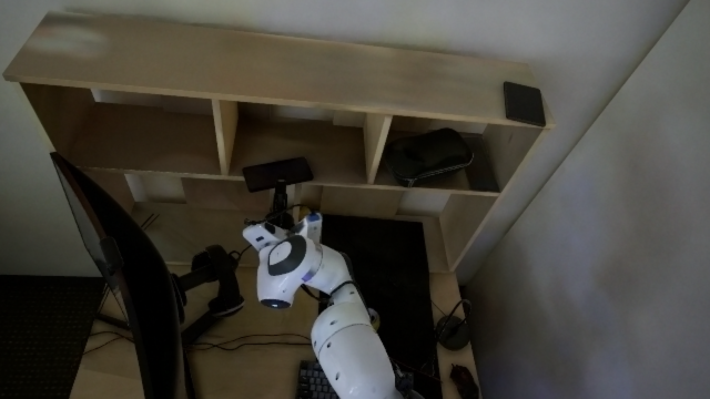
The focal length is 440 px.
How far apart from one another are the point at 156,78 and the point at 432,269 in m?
1.129

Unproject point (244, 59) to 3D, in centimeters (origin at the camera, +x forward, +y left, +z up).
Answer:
(104.5, 26.3, 33.5)

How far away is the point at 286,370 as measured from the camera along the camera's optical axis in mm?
1362

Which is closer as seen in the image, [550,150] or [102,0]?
[102,0]

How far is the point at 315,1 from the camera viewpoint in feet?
3.591

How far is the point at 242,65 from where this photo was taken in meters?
1.029

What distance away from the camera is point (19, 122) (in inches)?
53.06

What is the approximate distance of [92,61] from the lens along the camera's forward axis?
960 millimetres

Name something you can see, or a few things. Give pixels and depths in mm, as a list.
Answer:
- black desk lamp [462, 333]: 1504 mm
- black rounded bag [424, 166]: 1162 mm
- black computer mouse [460, 371]: 1410 mm
- black monitor [141, 293]: 895 mm

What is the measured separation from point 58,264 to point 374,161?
1696 mm

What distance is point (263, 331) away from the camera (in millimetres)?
1424

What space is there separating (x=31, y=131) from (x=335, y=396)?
125.1 centimetres

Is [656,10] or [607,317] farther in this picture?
[607,317]

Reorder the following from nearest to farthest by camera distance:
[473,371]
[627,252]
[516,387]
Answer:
[627,252] → [473,371] → [516,387]

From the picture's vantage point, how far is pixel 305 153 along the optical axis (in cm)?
126.5

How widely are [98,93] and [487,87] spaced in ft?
3.610

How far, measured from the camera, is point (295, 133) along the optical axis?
4.294 ft

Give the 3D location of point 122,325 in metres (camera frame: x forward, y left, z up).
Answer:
(1.356, 0.718, -0.389)
